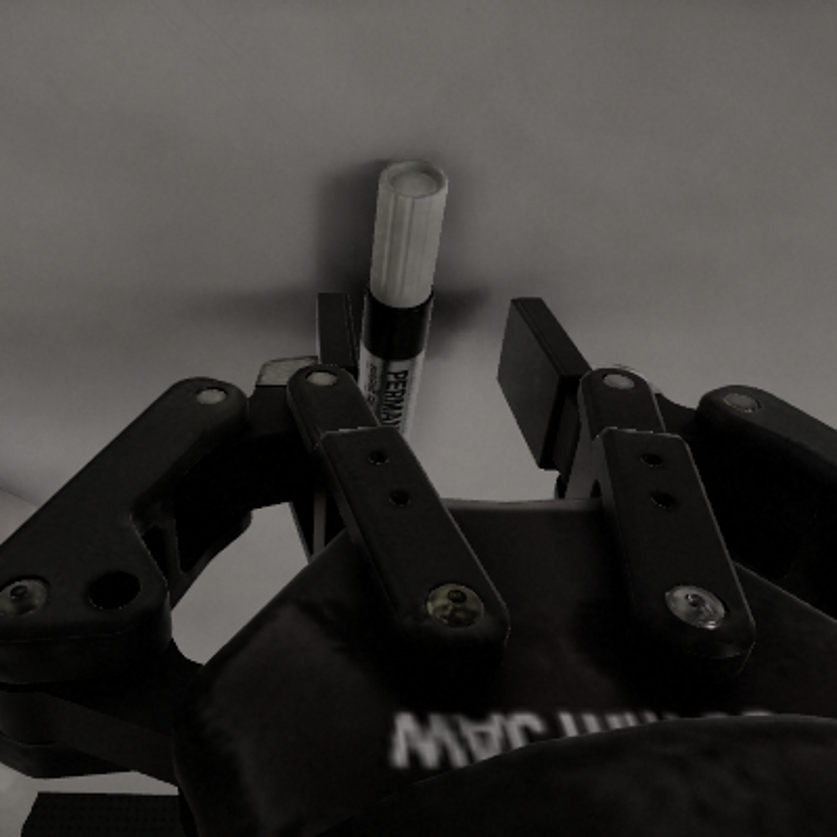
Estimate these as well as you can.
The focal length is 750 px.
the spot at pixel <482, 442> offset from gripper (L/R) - Right 2.5 cm
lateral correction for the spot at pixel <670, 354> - Right
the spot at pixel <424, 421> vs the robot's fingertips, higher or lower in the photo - Lower
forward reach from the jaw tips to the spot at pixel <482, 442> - 2.9 cm
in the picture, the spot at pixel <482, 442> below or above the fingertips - Below
